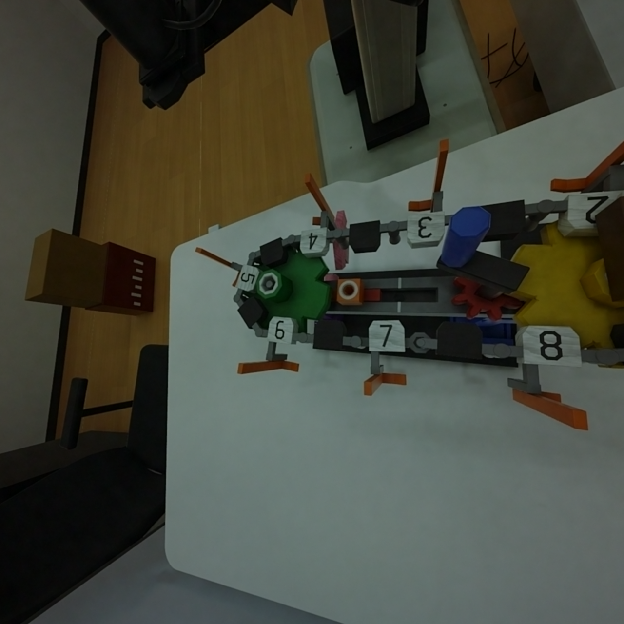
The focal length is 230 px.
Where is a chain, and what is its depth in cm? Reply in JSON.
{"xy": [458, 344], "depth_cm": 13.2}
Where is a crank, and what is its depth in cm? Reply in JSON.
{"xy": [462, 257], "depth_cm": 11.2}
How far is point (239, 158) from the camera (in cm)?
154.3
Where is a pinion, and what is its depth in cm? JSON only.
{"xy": [463, 283], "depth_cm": 15.6}
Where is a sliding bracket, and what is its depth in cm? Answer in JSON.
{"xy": [346, 289], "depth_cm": 18.5}
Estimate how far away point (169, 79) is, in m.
0.295
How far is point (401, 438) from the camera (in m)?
0.281
